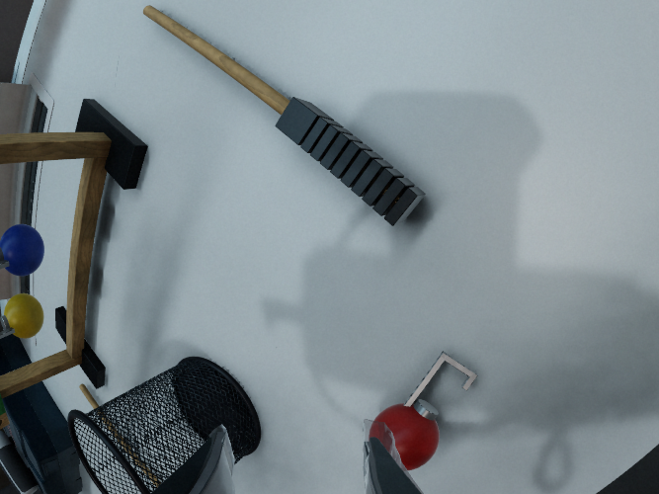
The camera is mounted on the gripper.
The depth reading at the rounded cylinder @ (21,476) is 0.43 m.
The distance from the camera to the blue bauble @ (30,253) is 0.18 m.
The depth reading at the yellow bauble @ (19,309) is 0.19 m.
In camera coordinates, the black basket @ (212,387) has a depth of 0.23 m.
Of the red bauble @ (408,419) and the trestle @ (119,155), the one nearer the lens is the red bauble.
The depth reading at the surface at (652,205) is 0.11 m.
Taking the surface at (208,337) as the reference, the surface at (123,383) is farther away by 0.08 m.
